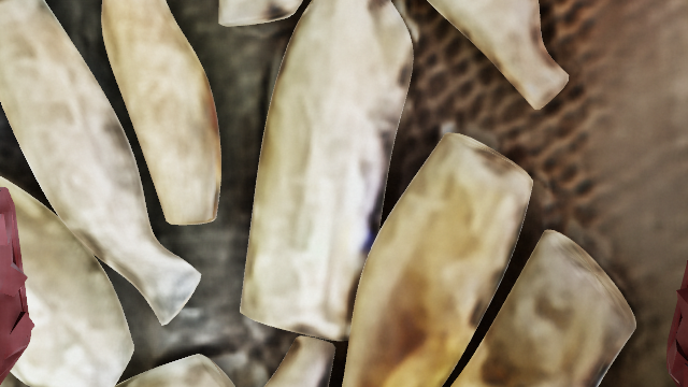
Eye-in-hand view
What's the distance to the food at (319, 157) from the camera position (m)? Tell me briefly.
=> Roughly 0.205 m from the viewpoint.
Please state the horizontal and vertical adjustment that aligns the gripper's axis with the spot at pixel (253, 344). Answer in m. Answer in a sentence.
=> Move the gripper 0.031 m left and 0.092 m down.
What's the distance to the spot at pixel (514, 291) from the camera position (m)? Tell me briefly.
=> Roughly 0.193 m from the viewpoint.
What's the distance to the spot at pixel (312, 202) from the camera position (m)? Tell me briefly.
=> Roughly 0.206 m from the viewpoint.
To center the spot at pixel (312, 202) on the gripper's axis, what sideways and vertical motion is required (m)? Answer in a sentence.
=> The in-plane displacement from the gripper axis to the spot at pixel (312, 202) amounts to 0.013 m left and 0.047 m down.
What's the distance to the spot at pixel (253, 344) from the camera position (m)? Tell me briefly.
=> Roughly 0.225 m from the viewpoint.
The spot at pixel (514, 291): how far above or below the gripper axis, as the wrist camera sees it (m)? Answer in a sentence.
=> Moving 0.062 m down aligns it.
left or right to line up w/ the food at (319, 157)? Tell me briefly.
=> Looks like left.
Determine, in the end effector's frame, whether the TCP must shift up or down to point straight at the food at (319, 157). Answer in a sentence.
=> Go down.
